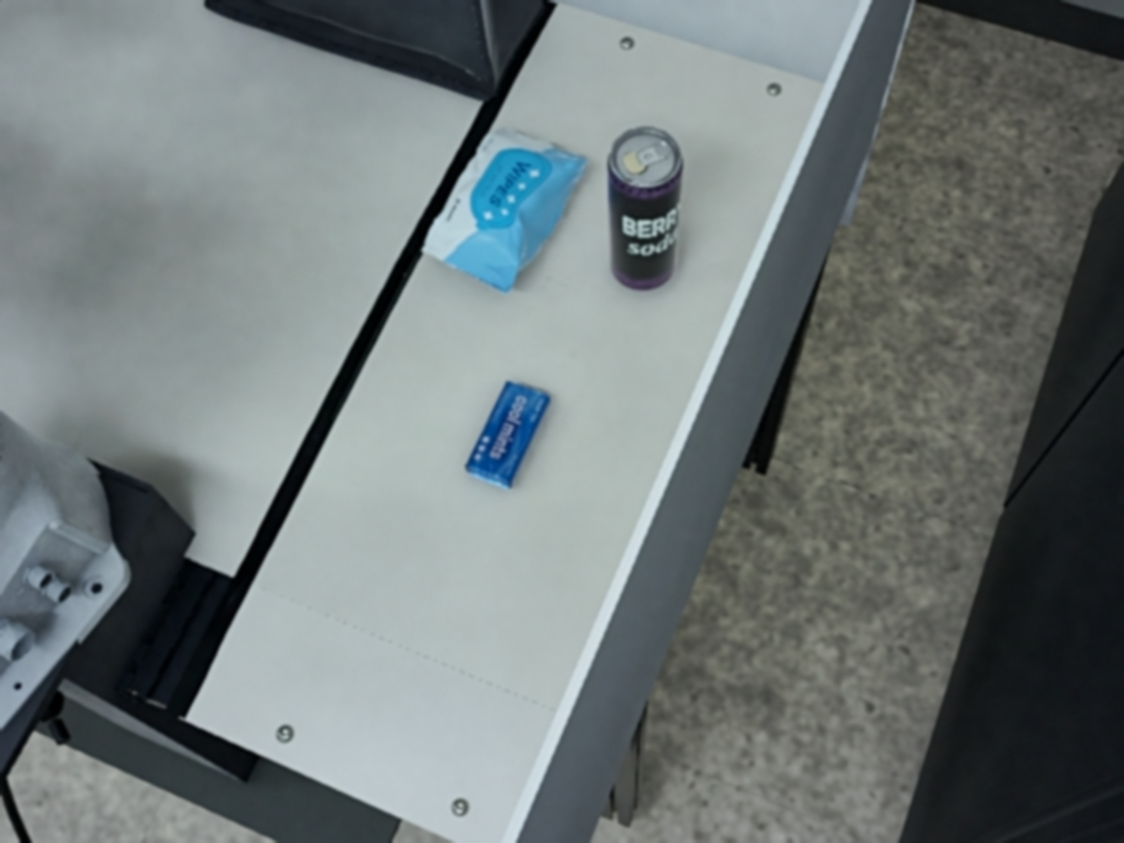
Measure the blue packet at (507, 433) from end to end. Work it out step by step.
True size ≈ 8.0 cm
Edge pixels: (486, 479), (529, 387)
Size in the image = √((529 - 486)² + (479 - 387)²) = 102 px
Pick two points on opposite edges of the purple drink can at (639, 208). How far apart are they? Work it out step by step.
True size ≈ 5.5 cm
Edge pixels: (607, 208), (680, 208)
Size in the image = 680 - 607 = 73 px
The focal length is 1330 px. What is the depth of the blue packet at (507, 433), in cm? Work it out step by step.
Depth = focal length × true size / size in the image = 1330 × 8.0 / 102 = 104.3 cm
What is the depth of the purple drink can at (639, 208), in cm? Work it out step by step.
Depth = focal length × true size / size in the image = 1330 × 5.5 / 73 = 100.2 cm
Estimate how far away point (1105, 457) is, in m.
1.235
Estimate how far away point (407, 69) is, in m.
1.190
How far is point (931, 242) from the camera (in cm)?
201.8
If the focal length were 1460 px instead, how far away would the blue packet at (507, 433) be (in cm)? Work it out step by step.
Depth = focal length × true size / size in the image = 1460 × 8.0 / 102 = 114.5 cm
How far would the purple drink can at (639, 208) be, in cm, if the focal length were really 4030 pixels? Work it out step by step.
Depth = focal length × true size / size in the image = 4030 × 5.5 / 73 = 303.6 cm
